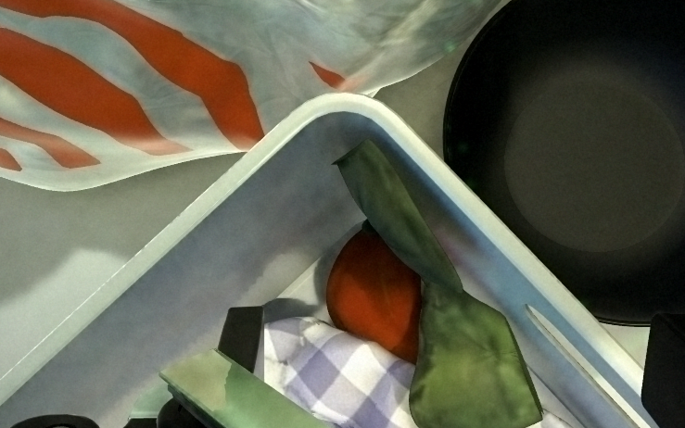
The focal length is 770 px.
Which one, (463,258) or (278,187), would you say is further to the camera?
(463,258)

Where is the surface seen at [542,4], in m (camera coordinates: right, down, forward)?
(0.098, -0.103, 0.380)

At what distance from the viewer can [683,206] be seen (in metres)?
0.408

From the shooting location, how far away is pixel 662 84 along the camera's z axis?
1.357 feet

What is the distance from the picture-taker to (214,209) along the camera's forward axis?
0.872 ft

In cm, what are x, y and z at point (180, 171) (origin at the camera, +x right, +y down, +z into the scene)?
(-9.2, -2.4, 43.4)

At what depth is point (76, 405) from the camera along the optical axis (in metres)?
0.317

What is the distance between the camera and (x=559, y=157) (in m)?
0.417

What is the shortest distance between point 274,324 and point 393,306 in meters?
0.061

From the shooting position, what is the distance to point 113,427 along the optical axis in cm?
38.0

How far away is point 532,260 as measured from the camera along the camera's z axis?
0.255m

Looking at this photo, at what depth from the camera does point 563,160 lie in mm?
417

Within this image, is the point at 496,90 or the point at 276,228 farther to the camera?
the point at 496,90

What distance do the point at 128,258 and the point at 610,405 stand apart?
0.259m

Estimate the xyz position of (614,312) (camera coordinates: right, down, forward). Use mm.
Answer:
(126, 46, 365)

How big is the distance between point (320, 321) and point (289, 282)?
0.126 feet

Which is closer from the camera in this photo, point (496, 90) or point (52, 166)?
point (52, 166)

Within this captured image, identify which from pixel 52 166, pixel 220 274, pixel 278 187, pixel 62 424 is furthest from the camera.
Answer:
pixel 52 166

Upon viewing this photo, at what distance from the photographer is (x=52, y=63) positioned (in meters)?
0.295

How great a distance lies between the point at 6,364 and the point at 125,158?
0.502 feet

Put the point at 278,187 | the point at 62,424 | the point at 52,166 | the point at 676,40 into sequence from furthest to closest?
1. the point at 676,40
2. the point at 52,166
3. the point at 278,187
4. the point at 62,424

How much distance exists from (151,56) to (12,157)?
112mm

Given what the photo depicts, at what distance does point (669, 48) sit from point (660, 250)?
105 mm
